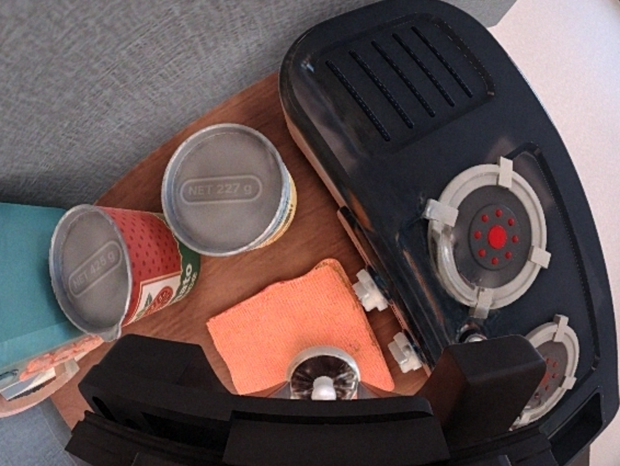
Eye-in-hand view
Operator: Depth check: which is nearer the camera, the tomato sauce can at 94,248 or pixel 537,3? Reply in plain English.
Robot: Of the tomato sauce can at 94,248 and pixel 537,3, the lower depth value goes to the tomato sauce can at 94,248.
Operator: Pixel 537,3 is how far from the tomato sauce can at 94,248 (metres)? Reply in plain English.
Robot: The tomato sauce can at 94,248 and pixel 537,3 are 1.983m apart.
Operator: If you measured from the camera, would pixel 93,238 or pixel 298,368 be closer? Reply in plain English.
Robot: In the comparison between pixel 93,238 and pixel 298,368, the closer to the camera is pixel 93,238.
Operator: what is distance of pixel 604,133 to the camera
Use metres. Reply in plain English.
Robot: From where the picture was taken, pixel 604,133 is about 0.832m away.
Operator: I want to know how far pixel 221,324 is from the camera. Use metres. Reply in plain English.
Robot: The distance from the camera to pixel 221,324 is 0.181m.
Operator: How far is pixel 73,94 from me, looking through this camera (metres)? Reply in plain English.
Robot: Seen from the camera, pixel 73,94 lies at a depth of 0.102m.
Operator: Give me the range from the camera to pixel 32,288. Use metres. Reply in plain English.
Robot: The range from the camera to pixel 32,288 is 0.109m.
